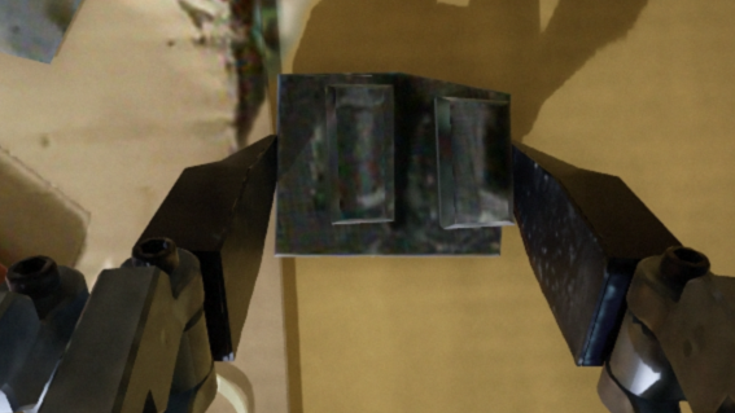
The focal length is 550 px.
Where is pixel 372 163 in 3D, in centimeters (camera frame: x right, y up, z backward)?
(0.1, 0.9, -11.7)

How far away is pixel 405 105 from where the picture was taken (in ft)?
0.407

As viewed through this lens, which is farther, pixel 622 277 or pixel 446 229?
pixel 446 229

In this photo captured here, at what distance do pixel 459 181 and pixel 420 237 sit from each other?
1.7 centimetres

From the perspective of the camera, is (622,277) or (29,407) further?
(622,277)

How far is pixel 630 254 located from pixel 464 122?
0.050 metres

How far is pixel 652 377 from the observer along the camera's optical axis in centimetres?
7.1

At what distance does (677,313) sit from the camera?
6.3cm

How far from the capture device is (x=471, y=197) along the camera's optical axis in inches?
4.65

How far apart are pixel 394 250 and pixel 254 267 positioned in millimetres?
38

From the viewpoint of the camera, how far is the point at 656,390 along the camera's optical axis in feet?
0.234

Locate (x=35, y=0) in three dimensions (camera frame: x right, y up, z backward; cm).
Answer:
(-7.7, 4.8, -12.6)

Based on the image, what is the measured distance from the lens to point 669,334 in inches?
2.52

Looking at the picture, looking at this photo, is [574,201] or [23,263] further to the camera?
[574,201]

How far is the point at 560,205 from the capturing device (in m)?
0.093

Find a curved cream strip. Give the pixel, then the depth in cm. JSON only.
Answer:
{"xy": [224, 389], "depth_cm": 13.4}

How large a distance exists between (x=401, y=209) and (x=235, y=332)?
0.177 feet

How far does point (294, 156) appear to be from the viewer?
4.90 inches
